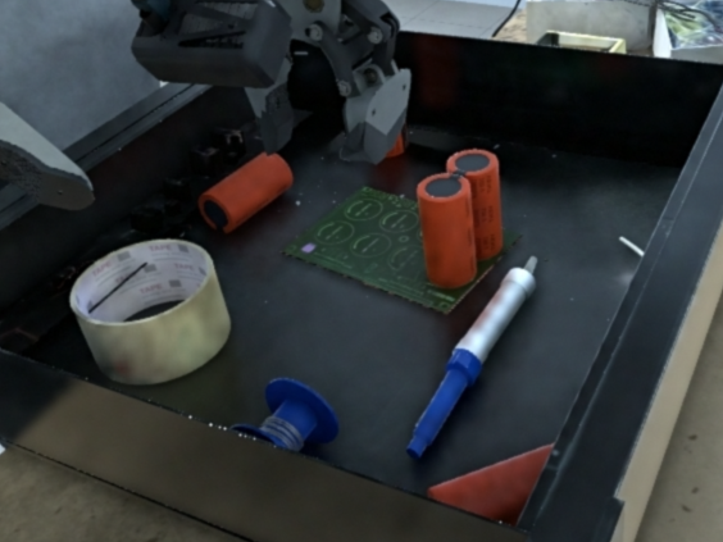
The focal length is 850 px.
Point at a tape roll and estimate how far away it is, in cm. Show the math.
Position in the image: (131, 344)
Endpoints: (84, 334), (220, 289)
Apparent span = sqrt((220 - 84)^2 + (334 - 289)^2) = 143 px
Real span: about 8.5 cm
Depth = focal length * real span / apparent span = 850 * 8.5 / 143 = 50.5 cm
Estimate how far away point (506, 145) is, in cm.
74.3
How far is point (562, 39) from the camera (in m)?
0.86
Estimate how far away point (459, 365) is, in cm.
50.3
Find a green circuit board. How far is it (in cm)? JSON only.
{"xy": [363, 229], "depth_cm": 65.4}
